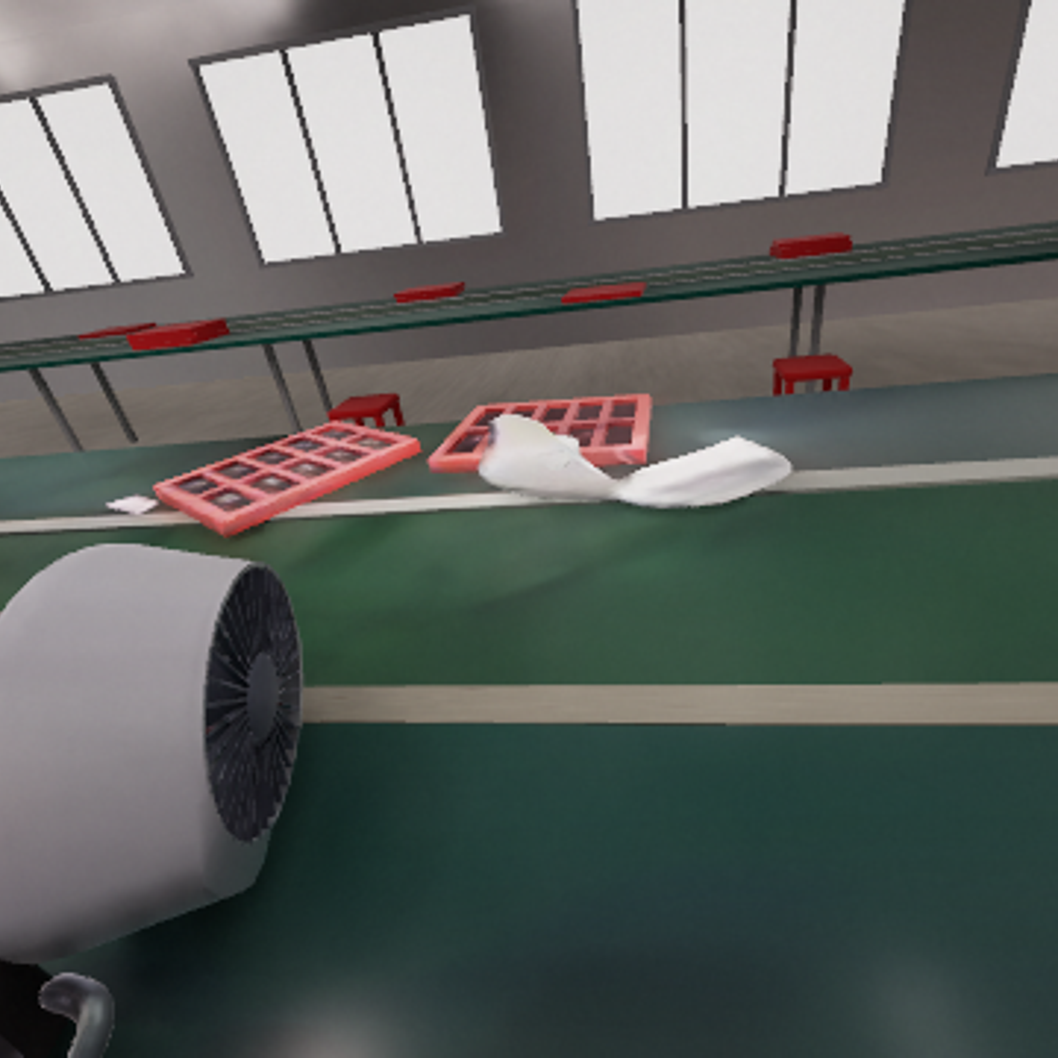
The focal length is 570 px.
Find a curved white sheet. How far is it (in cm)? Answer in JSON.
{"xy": [730, 471], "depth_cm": 88.2}
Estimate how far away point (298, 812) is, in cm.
45.7
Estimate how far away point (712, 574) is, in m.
0.685
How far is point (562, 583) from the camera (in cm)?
70.5
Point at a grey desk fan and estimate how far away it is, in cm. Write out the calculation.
Position in the image: (113, 709)
Edges: (127, 544), (127, 933)
Apparent size = 933 - 544 = 389 px
Physical size: about 22.7 cm
Distance from the camera = focal length * physical size / apparent size = 570 * 22.7 / 389 = 33.3 cm
